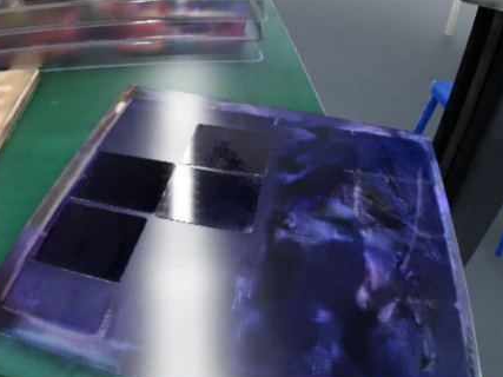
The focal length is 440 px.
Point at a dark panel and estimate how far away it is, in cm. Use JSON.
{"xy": [199, 186], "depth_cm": 27.7}
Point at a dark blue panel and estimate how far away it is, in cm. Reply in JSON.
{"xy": [308, 333], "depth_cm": 20.2}
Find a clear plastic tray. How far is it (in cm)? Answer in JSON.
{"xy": [117, 14], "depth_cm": 39.0}
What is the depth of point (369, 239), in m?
0.254
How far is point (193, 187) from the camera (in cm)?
27.6
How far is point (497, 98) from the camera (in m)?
0.476
